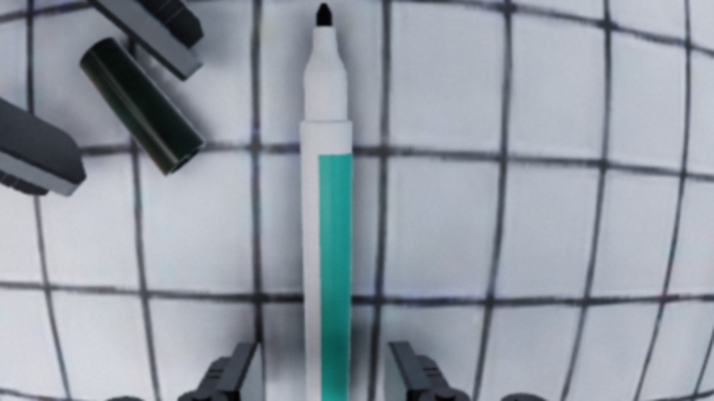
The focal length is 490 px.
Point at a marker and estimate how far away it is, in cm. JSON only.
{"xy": [334, 273], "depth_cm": 13.8}
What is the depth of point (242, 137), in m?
0.142
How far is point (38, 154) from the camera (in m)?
0.112
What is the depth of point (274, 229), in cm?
14.9
